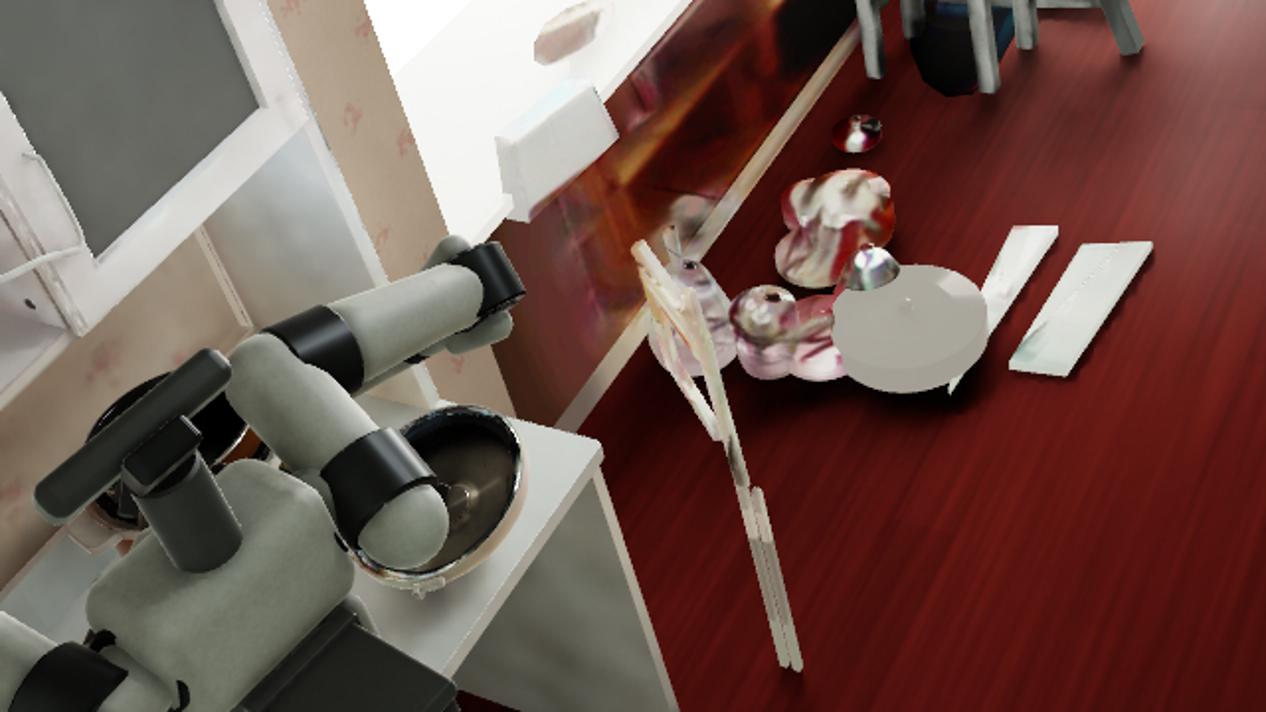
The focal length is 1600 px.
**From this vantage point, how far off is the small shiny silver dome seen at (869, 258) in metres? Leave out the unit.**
3.30

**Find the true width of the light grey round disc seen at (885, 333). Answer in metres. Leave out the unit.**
0.31

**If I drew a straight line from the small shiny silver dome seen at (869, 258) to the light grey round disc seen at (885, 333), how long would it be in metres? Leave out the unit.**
0.19

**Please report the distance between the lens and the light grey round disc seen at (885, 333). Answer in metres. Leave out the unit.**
3.18

